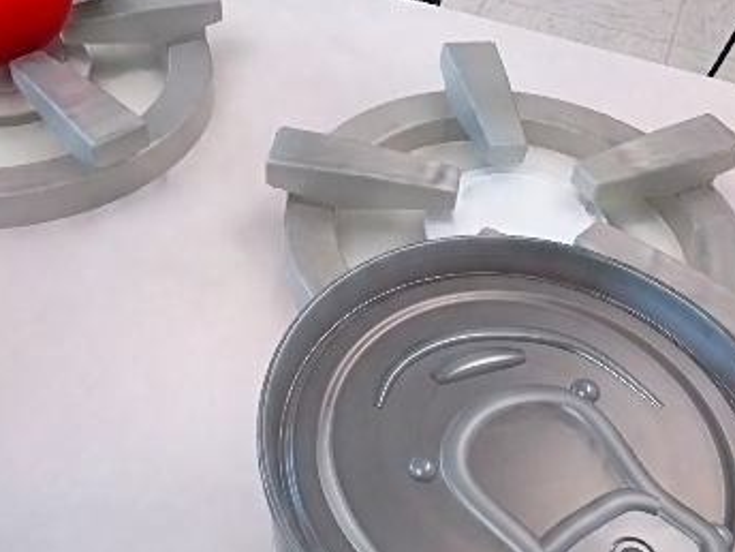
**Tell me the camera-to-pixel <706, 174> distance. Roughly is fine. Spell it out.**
Ten inches.

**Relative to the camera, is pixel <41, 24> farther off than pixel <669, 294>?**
Yes.

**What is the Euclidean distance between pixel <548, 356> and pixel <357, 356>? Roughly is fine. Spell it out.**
One inch.

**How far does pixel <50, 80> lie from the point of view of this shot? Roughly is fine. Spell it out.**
Nine inches.

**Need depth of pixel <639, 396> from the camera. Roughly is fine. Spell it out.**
Four inches.

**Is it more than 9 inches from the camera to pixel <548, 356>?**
No.

